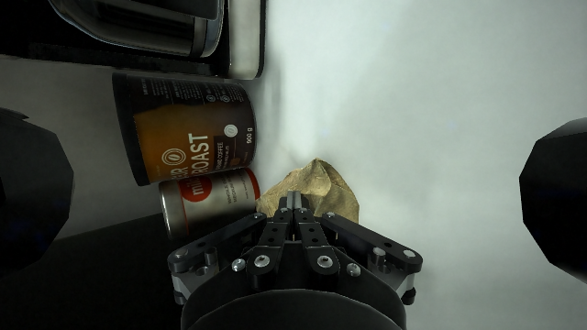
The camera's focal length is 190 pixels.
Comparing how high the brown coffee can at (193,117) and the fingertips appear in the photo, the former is higher.
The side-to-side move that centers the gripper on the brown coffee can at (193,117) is 133 millimetres to the left.
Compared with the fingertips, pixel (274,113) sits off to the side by 26 millimetres to the left.
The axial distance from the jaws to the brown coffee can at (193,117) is 95 millimetres.
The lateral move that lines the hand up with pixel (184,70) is 143 millimetres to the left.
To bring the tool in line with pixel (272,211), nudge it left.
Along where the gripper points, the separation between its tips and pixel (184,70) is 107 millimetres.
